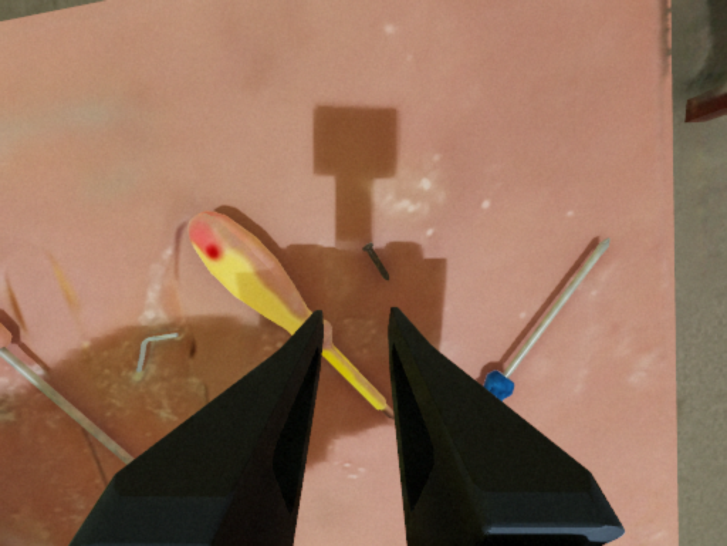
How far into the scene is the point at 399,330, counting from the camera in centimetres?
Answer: 8.6cm
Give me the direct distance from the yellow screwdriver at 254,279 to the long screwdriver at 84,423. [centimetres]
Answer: 14.2cm
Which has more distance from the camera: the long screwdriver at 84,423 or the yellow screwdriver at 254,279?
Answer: the long screwdriver
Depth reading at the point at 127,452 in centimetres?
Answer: 16.0cm
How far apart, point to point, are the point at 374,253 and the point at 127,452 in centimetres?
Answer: 19.2cm
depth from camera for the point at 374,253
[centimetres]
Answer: 14.6cm
